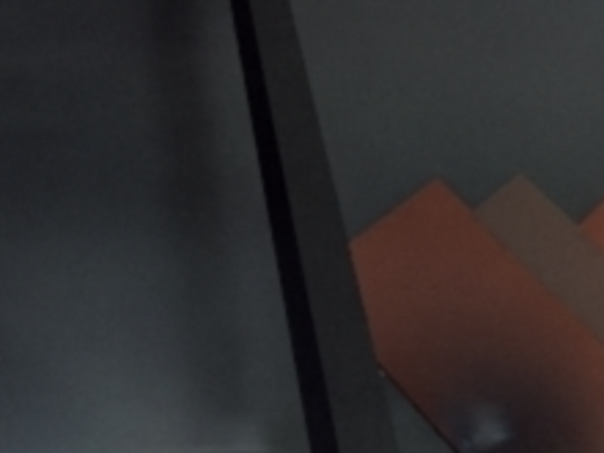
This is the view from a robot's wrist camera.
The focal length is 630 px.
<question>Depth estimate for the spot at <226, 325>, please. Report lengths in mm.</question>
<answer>553</answer>
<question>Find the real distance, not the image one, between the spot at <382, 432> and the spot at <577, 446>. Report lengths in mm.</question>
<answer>296</answer>
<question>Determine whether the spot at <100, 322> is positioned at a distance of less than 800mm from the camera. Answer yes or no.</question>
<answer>yes</answer>
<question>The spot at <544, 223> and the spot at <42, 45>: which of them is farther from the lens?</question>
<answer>spot at <544, 223></answer>
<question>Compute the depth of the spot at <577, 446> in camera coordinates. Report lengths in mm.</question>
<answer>627</answer>
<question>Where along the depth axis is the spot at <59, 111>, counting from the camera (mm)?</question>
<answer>596</answer>
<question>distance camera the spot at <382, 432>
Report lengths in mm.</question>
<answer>406</answer>
